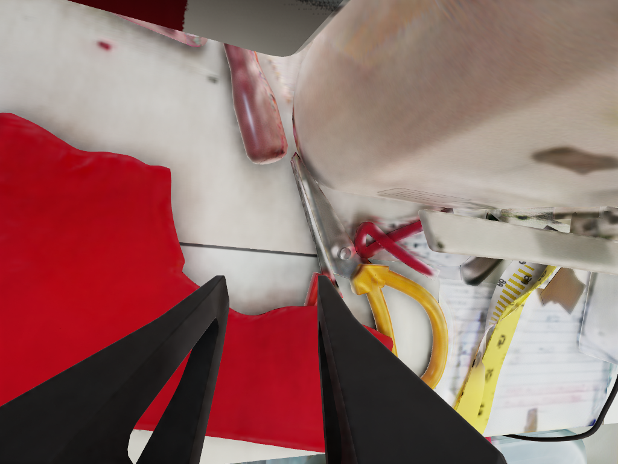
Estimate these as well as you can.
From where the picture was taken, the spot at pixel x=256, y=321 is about 171 millimeters away.
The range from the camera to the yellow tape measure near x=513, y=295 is 211 millimeters.
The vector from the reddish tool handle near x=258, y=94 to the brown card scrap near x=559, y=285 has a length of 257 millimeters.
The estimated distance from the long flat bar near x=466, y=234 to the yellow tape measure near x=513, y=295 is 121 millimeters.
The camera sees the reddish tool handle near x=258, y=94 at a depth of 156 millimeters.
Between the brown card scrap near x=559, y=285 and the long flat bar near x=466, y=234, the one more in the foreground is the long flat bar.
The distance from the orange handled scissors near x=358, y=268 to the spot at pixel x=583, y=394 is 230 millimeters.
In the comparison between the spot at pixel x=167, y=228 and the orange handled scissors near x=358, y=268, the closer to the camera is the spot at pixel x=167, y=228.
